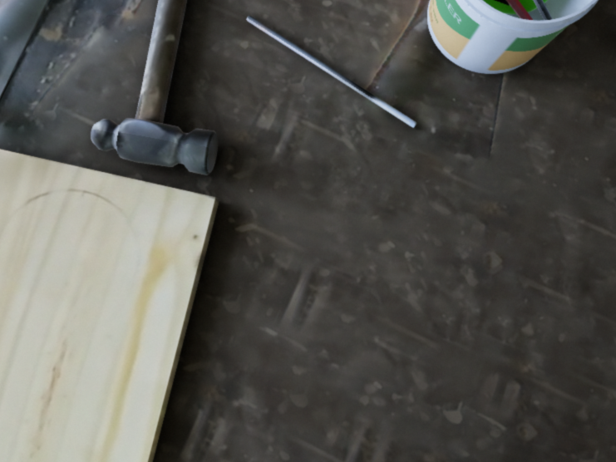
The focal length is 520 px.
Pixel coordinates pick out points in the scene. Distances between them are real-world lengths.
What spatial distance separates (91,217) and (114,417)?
150 mm

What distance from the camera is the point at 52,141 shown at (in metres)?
0.421

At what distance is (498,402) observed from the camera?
15.91 inches

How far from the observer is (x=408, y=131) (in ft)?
1.401

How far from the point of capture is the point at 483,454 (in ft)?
1.312

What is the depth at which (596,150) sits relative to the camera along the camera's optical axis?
1.404 feet

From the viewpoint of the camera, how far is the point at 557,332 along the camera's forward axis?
411 millimetres

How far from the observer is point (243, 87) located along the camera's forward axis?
429 millimetres

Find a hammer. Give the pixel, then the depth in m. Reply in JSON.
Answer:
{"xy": [152, 144], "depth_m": 0.388}

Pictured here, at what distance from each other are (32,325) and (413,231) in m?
0.303

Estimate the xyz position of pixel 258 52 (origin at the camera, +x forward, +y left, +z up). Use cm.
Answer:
(43.3, 4.3, 15.3)

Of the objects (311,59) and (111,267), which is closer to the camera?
(111,267)

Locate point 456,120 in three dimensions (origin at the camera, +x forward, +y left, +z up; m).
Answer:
(0.429, -0.123, 0.092)

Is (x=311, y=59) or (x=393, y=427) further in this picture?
(x=311, y=59)

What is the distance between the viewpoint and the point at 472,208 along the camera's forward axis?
1.380 ft

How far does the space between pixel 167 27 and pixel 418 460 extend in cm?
39.1

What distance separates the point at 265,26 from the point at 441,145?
0.586ft
